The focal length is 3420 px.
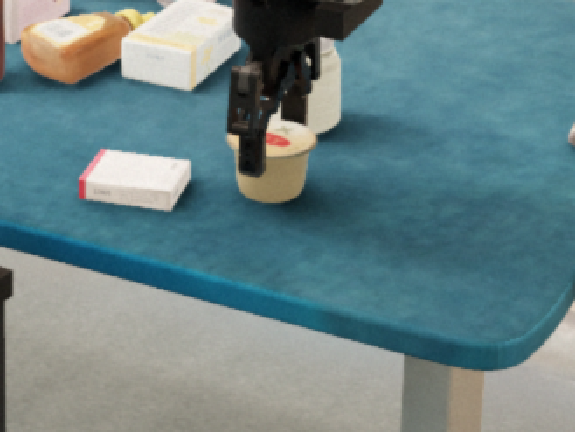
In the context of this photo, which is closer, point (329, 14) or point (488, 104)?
point (329, 14)

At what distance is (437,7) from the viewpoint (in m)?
3.343

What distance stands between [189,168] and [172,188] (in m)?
0.056

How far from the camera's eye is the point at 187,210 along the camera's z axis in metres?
2.919

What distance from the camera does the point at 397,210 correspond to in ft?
9.617

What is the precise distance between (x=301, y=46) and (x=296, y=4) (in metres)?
0.085

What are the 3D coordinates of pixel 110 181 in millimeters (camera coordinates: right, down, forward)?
(-151, -30, 2925)

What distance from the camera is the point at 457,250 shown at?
9.399ft

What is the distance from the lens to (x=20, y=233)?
113.83 inches

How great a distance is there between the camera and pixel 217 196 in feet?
9.665

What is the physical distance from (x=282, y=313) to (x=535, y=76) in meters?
0.514

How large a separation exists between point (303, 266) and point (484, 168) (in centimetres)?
25.7

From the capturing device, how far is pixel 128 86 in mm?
3151

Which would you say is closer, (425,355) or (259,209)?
(425,355)

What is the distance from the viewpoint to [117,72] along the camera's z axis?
317.9cm

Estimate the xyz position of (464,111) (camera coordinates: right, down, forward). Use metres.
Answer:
(0.161, -0.096, 3.123)
